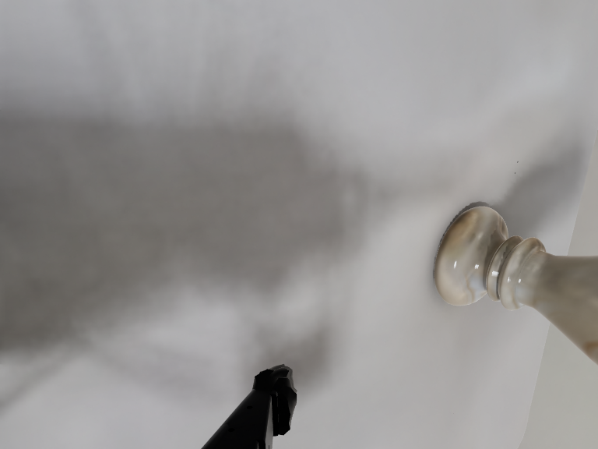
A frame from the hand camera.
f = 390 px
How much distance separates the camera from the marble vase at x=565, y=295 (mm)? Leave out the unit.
210
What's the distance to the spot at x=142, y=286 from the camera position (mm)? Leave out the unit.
147
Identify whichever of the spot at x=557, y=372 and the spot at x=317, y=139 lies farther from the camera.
spot at x=557, y=372
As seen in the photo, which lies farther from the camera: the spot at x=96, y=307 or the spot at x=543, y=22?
spot at x=543, y=22
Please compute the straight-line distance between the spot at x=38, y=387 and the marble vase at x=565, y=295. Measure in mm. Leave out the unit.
248
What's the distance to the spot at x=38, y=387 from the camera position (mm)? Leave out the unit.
135
